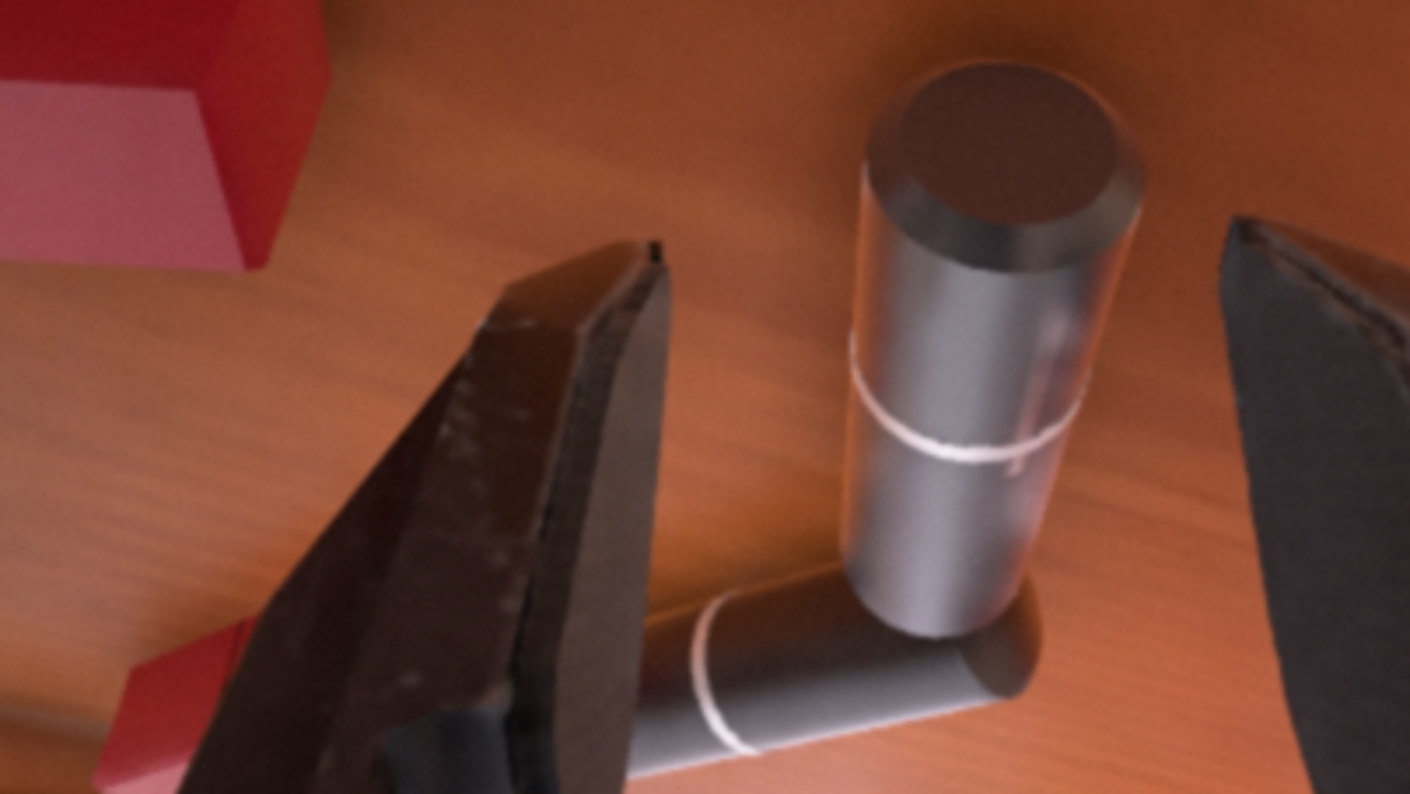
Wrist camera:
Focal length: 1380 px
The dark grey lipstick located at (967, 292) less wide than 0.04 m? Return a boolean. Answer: true
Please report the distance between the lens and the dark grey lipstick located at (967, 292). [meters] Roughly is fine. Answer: 0.10 m
